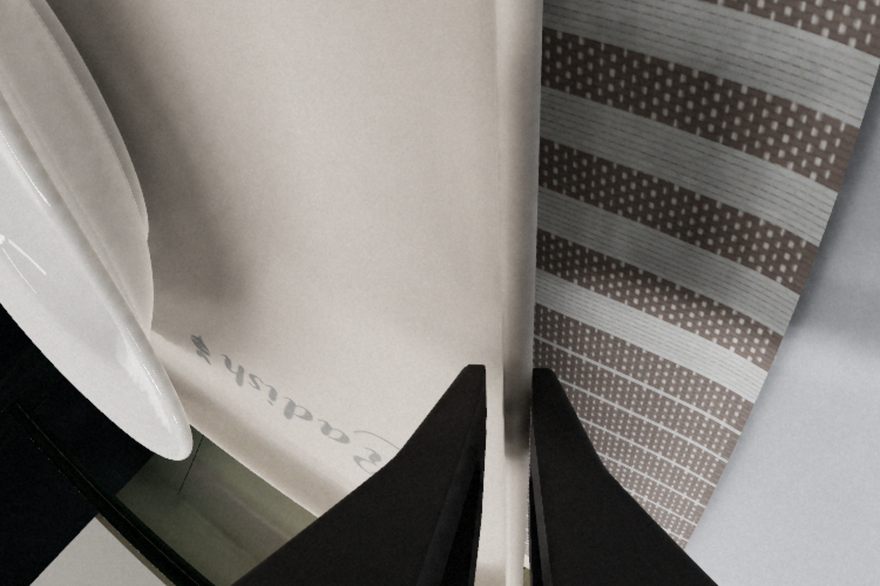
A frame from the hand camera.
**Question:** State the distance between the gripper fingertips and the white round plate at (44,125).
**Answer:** Close to 4.0 in.

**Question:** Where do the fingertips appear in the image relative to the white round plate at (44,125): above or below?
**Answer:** The fingertips appear below the white round plate at (44,125) in the image.

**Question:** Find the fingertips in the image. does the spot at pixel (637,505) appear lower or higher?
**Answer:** The spot at pixel (637,505) is lower in the image.

